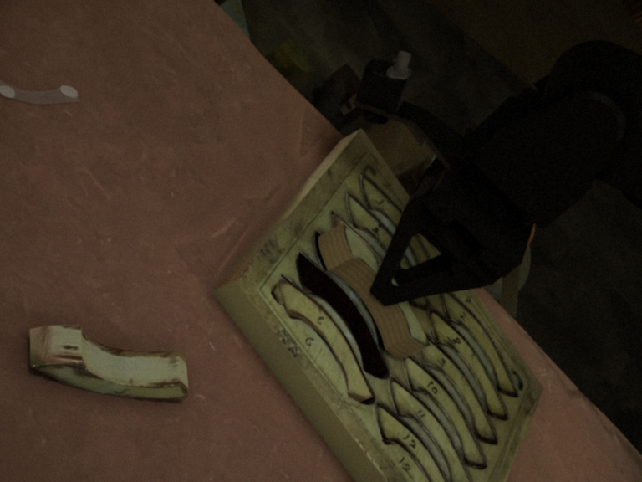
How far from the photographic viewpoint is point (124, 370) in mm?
643

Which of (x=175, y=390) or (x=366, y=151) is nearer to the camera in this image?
(x=175, y=390)

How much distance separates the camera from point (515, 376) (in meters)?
0.920

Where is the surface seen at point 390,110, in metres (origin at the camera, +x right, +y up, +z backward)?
(0.041, 0.075, -0.735)

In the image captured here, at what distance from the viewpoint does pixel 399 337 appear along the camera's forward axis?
79.3cm

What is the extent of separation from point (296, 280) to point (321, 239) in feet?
0.116

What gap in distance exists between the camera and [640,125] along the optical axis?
68.2cm

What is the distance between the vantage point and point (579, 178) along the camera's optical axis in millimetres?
694

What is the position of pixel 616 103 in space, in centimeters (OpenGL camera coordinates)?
(15.8, 7.3, -67.5)

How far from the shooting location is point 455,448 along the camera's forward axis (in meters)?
0.829

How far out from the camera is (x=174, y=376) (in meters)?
0.651

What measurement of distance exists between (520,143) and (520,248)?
6.7 centimetres

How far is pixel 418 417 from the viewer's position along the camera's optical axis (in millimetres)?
810

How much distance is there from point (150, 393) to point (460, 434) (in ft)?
0.859

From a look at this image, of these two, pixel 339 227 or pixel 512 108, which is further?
pixel 339 227

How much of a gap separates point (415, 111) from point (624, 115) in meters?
0.127

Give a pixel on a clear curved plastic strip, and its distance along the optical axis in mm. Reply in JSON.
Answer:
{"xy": [6, 89], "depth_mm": 674}

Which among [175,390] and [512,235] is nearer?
[175,390]
